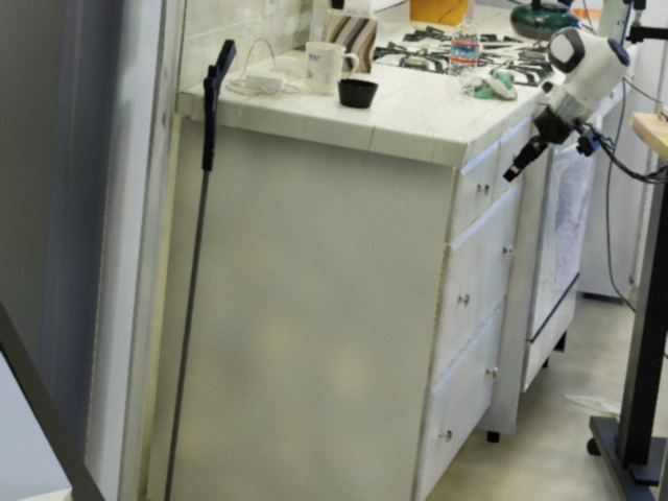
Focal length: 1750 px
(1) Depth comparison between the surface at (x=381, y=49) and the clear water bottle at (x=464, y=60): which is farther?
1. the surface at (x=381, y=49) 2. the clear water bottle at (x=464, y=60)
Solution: 1
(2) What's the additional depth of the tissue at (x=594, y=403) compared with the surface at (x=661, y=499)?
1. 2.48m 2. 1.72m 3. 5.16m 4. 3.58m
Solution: 1
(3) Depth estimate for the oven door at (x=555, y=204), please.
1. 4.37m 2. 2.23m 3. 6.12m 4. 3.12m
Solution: 1
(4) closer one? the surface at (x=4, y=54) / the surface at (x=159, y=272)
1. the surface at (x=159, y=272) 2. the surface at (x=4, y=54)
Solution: 2
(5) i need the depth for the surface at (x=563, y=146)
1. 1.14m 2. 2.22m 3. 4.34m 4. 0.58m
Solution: 3
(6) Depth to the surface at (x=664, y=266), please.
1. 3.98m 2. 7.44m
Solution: 1
